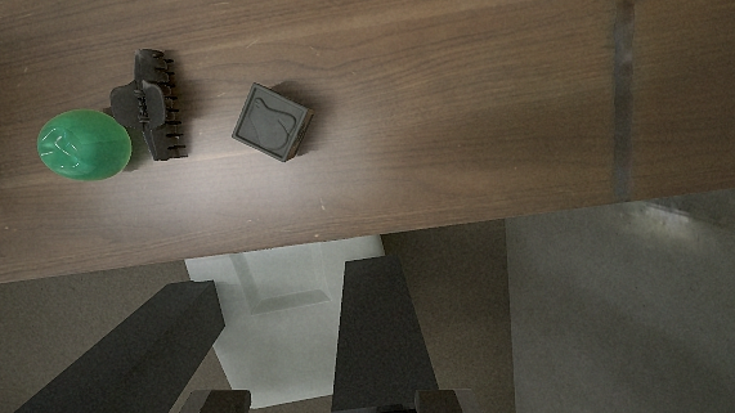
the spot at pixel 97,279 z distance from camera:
1.299 meters
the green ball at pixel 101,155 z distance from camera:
0.303 meters
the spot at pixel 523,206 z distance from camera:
0.389 meters
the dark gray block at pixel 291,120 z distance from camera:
0.309 meters
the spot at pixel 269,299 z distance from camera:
0.979 meters
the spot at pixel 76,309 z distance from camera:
1.324 meters
